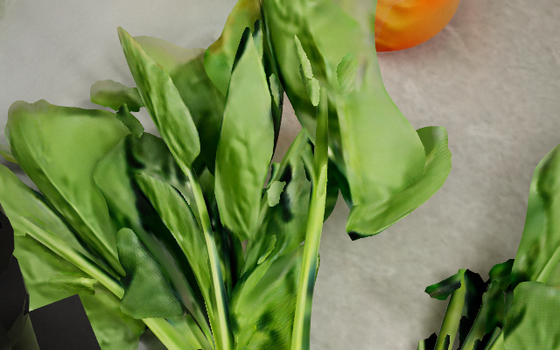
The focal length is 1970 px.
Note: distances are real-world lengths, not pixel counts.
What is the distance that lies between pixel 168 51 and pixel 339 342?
0.538ft

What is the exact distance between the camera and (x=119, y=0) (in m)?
1.027

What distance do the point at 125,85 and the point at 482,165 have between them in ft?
0.609

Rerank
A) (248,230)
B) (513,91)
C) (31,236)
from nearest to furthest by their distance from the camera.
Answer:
(248,230) < (31,236) < (513,91)

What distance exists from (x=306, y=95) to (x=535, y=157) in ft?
0.536

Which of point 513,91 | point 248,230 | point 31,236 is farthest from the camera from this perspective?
point 513,91

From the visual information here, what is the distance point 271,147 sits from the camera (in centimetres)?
87.5

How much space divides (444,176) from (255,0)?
0.403ft

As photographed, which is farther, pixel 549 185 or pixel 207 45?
pixel 207 45

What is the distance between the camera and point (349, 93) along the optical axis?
868mm

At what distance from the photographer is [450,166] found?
880 millimetres

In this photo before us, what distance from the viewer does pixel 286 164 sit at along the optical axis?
88.5cm

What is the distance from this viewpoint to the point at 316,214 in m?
0.869

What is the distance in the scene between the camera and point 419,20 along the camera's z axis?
3.217ft

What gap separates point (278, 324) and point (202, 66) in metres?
0.143

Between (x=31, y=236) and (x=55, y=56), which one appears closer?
(x=31, y=236)

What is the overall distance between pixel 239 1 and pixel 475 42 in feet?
0.518

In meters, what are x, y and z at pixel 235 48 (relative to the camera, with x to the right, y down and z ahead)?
(-0.021, -0.059, 0.922)

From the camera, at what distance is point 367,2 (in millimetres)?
865

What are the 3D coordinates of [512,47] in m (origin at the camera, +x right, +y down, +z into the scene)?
(0.120, -0.066, 1.015)

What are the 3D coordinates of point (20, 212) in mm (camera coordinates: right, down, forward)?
(-124, 18, 941)

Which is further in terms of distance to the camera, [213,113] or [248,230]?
[213,113]

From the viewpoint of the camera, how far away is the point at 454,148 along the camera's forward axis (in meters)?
0.988
